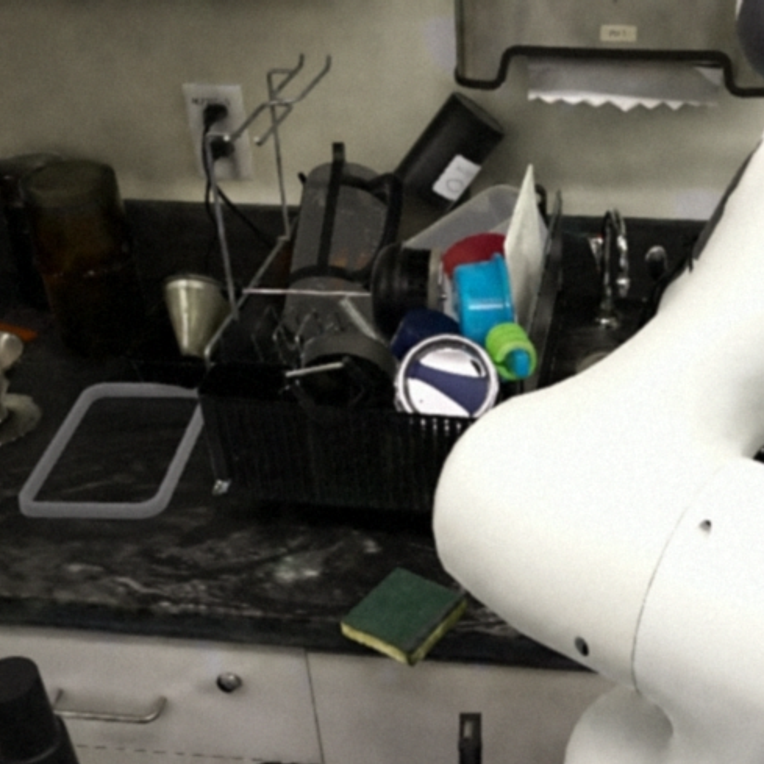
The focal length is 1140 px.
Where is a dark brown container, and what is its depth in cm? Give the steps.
Position in the image: (83, 332)
Edges: (54, 321), (145, 301)
Size in pixels = sqrt((145 - 54)^2 + (321 - 301)^2) = 93 px
True size ≈ 10.2 cm
Distance = focal length * true size / size in pixels = 1140 * 10.2 / 93 = 125.0 cm
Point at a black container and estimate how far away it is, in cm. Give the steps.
Position in the image: (458, 124)
Edges: (408, 151), (462, 191)
Size in pixels = sqrt((462 - 408)^2 + (191 - 151)^2) = 67 px
True size ≈ 7.3 cm
Distance = focal length * true size / size in pixels = 1140 * 7.3 / 67 = 124.2 cm
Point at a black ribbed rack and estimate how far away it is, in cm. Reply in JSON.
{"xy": [313, 475], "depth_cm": 100.3}
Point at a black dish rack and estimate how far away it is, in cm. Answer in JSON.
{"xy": [258, 335], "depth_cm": 114.5}
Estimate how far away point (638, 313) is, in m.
1.40
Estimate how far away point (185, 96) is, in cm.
134.5
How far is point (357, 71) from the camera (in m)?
1.31
